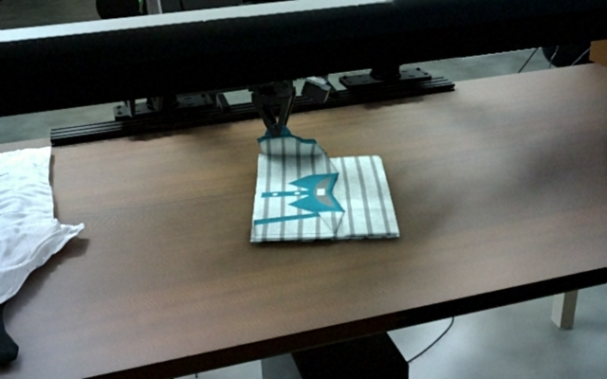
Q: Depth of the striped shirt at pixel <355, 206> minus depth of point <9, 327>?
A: Around 232 millimeters deeper.
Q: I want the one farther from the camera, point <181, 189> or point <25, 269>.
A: Point <181, 189> is more distant.
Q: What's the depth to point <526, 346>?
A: Roughly 1954 millimeters from the viewpoint.
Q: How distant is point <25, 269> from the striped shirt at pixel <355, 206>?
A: Somewhere around 488 millimeters.
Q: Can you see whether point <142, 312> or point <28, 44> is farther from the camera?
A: point <142, 312>
